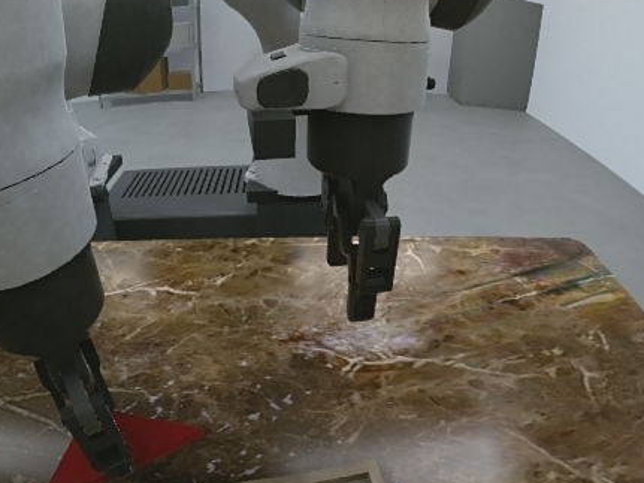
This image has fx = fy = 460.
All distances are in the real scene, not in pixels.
As the crow flies, point column 580, row 371 to point column 183, row 316 is 43.1 cm.
Ranking point column 115, row 168 and point column 183, row 316 by depth, the farther comes out as point column 115, row 168.
The straight-line distance between point column 115, row 168 and point column 543, row 265 is 77.1 cm.
The distance between the camera and point column 117, row 195 comes out to 95.5 cm.
Seen from the camera, point column 638, row 380 lies at a depth of 39.8 cm.
Between point column 543, row 265 and point column 145, row 231, the one lying at greater depth is point column 145, row 231.
